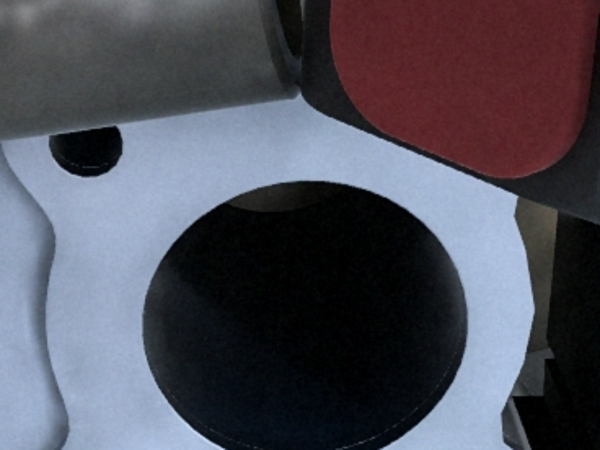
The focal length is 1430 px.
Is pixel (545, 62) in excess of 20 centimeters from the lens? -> No.
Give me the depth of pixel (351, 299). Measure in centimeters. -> 28 centimeters.
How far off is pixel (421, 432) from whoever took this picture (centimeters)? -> 23 centimeters.
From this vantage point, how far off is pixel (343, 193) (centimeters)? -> 32 centimeters.
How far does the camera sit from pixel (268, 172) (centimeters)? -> 21 centimeters.
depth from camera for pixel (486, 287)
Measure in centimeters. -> 22 centimeters.
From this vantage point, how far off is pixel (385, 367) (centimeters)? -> 25 centimeters.
